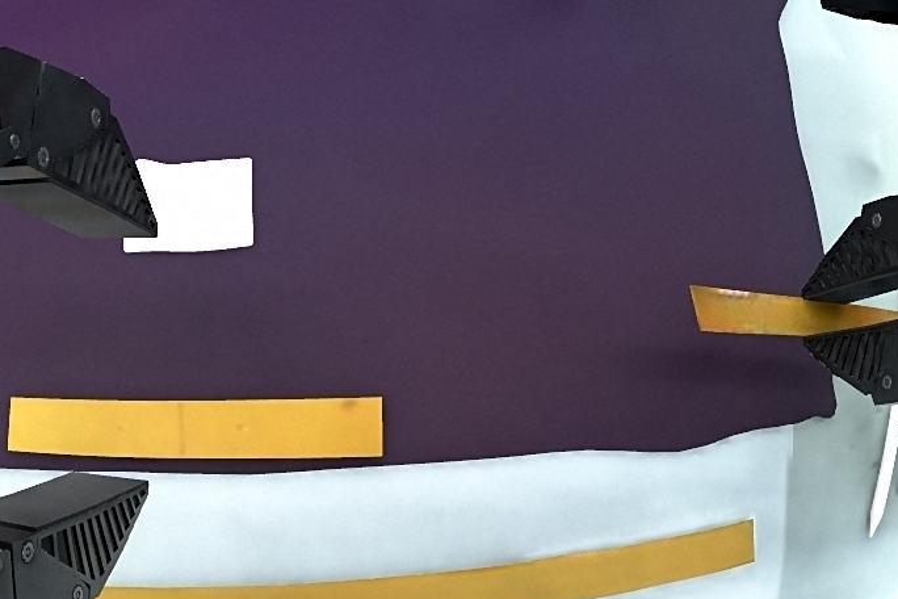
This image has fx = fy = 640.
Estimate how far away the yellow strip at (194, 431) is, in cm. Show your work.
True size ≈ 2.5 cm
Edges: (194, 400), (195, 458)
Size in pixels = √((195 - 194)² + (458 - 400)²) = 58 px
Depth = focal length · true size / size in pixels = 640 · 2.5 / 58 = 27.6 cm
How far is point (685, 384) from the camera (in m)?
0.279
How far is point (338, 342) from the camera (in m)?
0.271
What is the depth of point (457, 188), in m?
0.280
